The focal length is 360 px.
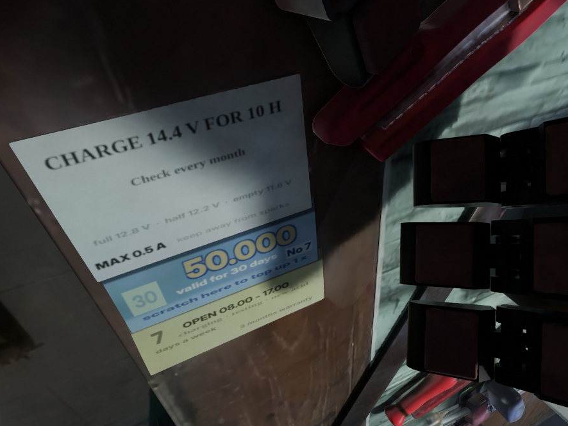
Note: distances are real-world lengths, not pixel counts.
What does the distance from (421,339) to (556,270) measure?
0.169ft

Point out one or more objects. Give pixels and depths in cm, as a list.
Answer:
- blue-grey rounded block [508, 401]: 35.6 cm
- small dark pink block [475, 417]: 37.4 cm
- dark flat metal bar [396, 350]: 23.9 cm
- red screwdriver [429, 385]: 28.0 cm

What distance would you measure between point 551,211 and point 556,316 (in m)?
0.118

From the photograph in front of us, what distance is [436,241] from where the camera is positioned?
0.138 m

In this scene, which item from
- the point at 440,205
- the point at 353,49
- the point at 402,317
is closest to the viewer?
the point at 353,49

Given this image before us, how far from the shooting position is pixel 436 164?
5.44 inches

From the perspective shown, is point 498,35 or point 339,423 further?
point 339,423

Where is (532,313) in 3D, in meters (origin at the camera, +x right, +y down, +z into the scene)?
(0.088, 0.036, 0.121)

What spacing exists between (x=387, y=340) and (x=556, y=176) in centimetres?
15.5

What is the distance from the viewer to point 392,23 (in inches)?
3.86

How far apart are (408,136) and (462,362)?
0.086m

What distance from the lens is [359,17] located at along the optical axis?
0.091 m

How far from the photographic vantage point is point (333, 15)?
8.8 cm

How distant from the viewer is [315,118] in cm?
12.7

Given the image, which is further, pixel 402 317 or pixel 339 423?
pixel 339 423

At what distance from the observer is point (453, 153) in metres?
0.136

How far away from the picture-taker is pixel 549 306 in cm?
22.2

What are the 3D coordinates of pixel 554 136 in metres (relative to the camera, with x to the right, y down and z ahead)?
(0.091, -0.025, 0.118)
